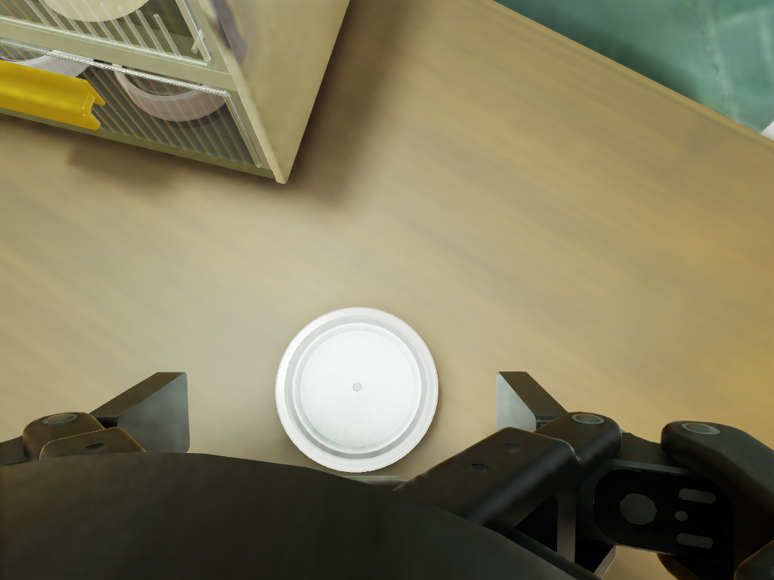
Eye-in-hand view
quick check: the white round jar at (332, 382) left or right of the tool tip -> Easy: left.
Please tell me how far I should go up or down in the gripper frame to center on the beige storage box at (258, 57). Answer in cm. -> For the arm to point straight at the beige storage box at (258, 57), its up/down shift in the gripper's own frame is 11.7 cm up.
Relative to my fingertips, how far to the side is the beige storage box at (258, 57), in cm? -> I'd say 3.7 cm to the left.
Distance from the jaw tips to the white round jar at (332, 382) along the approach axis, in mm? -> Approx. 73 mm.
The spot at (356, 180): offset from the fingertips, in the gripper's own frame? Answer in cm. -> In gripper coordinates, the offset from the fingertips to the spot at (356, 180) is 0.4 cm to the left, 8.0 cm up and 13.2 cm forward.
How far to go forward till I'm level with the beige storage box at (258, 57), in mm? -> 51 mm.
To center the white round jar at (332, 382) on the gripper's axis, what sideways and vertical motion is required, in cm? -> It's 1.2 cm to the left and 1.5 cm down in the gripper's frame.
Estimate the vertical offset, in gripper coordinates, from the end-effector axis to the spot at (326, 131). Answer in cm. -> For the arm to point straight at the spot at (326, 131), its up/down shift in the gripper's frame is 10.9 cm up.
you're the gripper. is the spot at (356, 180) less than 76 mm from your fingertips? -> no
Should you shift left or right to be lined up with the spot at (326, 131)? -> Left.
